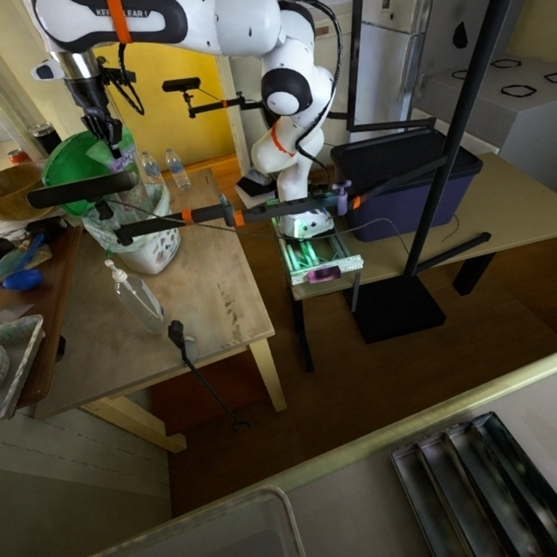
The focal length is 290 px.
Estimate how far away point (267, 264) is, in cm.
222.9
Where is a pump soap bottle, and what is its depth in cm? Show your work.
Position in the image: (130, 291)
Opposite edges: (131, 312), (153, 295)
Size in pixels = sqrt((153 - 131)^2 + (312 - 295)^2) = 28 px
True size ≈ 7.1 cm
Depth = focal length * true size / size in pixels = 290 * 7.1 / 28 = 73.5 cm
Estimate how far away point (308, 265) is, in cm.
108.1
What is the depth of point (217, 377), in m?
1.41
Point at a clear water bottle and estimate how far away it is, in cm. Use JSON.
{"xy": [153, 169], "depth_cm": 127.4}
